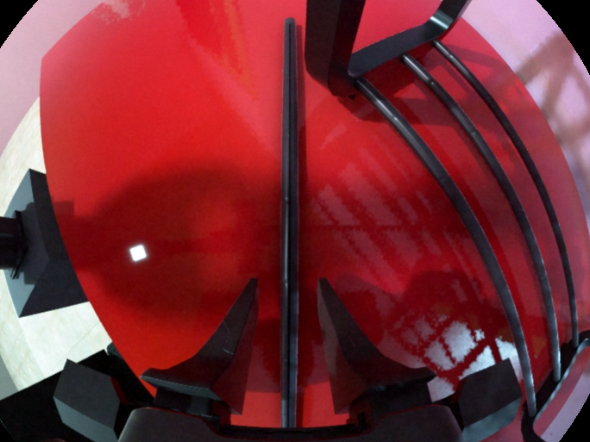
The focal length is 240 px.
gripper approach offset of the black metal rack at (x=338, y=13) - 18 millimeters
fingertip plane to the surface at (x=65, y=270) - 35 millimeters
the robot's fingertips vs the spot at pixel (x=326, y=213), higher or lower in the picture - lower
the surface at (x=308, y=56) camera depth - 101 millimeters
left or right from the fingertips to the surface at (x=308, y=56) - right
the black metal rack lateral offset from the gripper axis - 20 millimeters to the right
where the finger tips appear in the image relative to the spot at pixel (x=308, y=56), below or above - below
